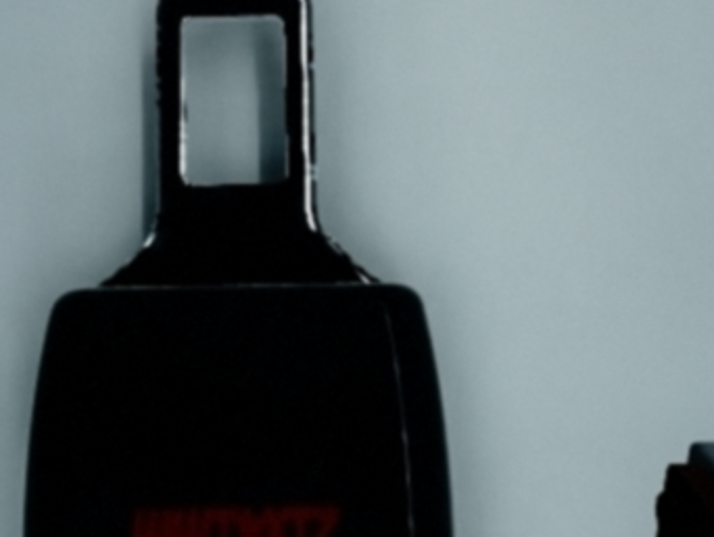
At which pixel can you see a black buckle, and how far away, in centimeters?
(228, 481), 9.6 centimeters

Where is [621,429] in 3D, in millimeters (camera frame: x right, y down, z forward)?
(37, 23, 132)

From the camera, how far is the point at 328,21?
131 millimetres

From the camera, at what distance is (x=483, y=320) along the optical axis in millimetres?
131

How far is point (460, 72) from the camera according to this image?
0.13m

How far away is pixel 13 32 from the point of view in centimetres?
12.6

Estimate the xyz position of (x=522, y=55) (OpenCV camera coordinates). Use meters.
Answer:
(0.025, -0.032, 0.133)

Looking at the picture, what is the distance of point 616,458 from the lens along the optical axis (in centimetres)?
13.2

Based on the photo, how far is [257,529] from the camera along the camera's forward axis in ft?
0.32

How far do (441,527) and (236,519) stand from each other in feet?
0.07

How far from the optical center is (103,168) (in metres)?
0.13

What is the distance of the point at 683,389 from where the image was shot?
0.437 feet
